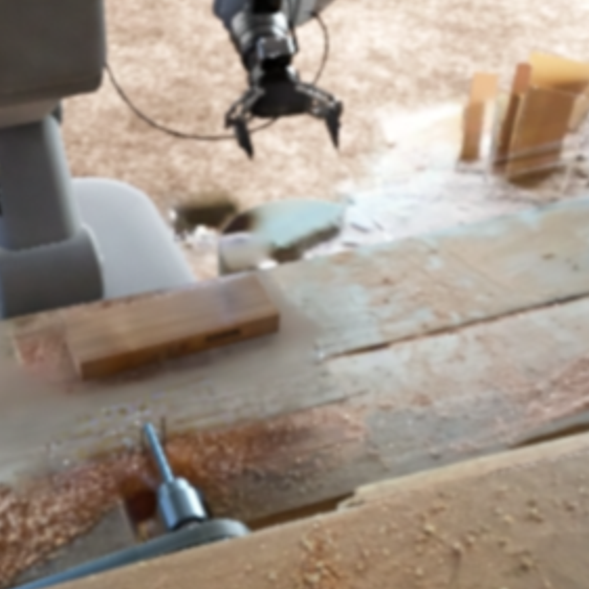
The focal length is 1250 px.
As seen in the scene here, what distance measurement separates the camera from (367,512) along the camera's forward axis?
1.164 meters

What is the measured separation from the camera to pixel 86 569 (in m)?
1.147

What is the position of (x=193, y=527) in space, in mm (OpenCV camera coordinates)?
(-93, 214, 1175)

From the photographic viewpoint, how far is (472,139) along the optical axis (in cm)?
320.7

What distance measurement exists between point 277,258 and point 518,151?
0.924 meters

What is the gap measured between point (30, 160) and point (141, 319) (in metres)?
0.900

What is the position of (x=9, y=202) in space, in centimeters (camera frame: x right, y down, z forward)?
(-51.3, -16.6, 224.2)

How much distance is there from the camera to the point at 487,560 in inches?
44.53

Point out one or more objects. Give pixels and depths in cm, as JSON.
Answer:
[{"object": "light brown wood plank", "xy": [145, 342], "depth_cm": 142.7}]

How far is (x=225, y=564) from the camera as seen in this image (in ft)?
3.639

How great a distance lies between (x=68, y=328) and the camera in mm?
1443

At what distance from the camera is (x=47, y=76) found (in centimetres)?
184.2

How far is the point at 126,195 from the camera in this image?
8.458ft
